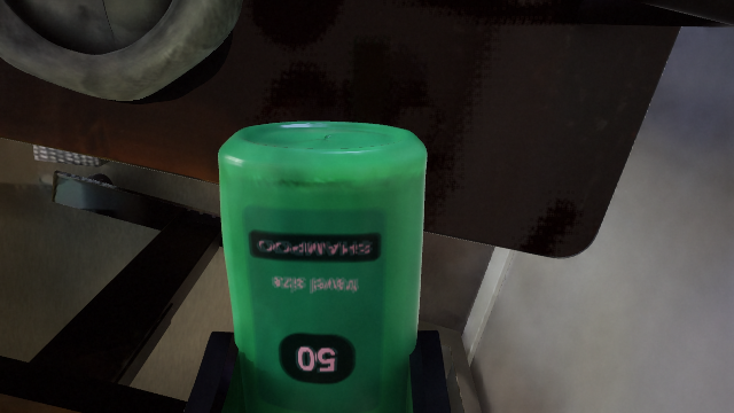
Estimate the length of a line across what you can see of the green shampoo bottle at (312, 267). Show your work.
Physical size: about 3.8 cm
Edge pixels: (226, 267), (420, 267)
Size in the image = 420 - 226 = 194 px
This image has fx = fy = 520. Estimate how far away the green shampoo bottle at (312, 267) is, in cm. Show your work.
Depth = focal length * physical size / size in the image = 520 * 3.8 / 194 = 10.2 cm
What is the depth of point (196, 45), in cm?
14.1
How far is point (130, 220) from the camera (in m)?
1.063
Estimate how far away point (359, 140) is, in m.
0.096
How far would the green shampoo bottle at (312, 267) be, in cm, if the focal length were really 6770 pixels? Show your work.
Depth = focal length * physical size / size in the image = 6770 * 3.8 / 194 = 132.6 cm
